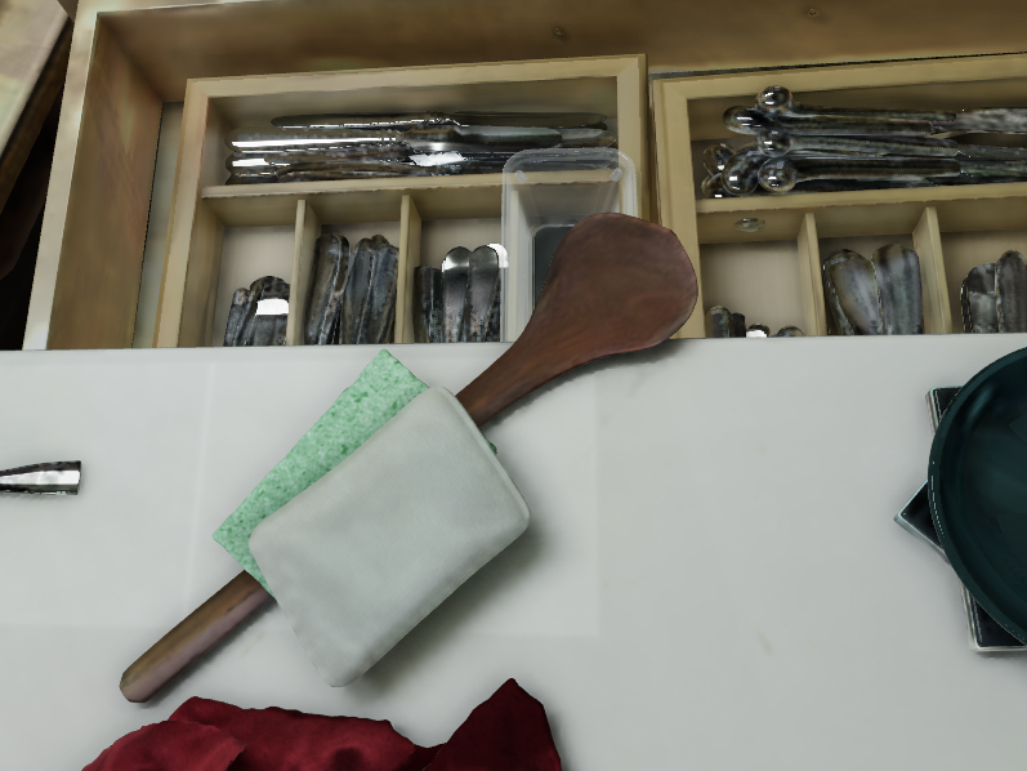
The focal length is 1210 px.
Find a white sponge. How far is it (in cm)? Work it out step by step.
Position in the image: (338, 583)
Edge pixels: (286, 618), (493, 451)
Size in the image = √((493 − 286)² + (618 − 451)²) = 266 px
Actual size ≈ 10.5 cm
Depth = focal length × actual size / size in the image = 1210 × 10.5 / 266 = 47.8 cm
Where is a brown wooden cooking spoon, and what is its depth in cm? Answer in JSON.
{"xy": [603, 283], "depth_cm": 53.9}
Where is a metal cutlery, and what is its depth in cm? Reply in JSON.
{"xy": [775, 96], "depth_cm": 69.8}
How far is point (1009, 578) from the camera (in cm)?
45.1
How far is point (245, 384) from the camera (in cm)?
55.3
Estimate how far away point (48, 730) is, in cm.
50.8
